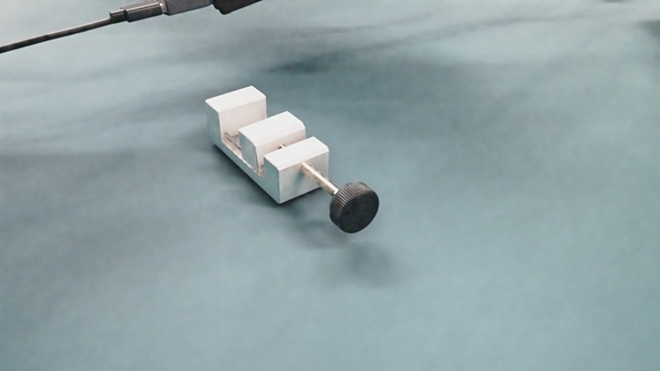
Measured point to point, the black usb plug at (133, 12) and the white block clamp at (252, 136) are 12 cm apart.
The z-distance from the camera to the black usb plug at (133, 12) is 31 cm.
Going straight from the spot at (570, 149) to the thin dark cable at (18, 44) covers 27 cm.
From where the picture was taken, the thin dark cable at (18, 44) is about 29 cm away.
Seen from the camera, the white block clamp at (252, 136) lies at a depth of 25 cm.
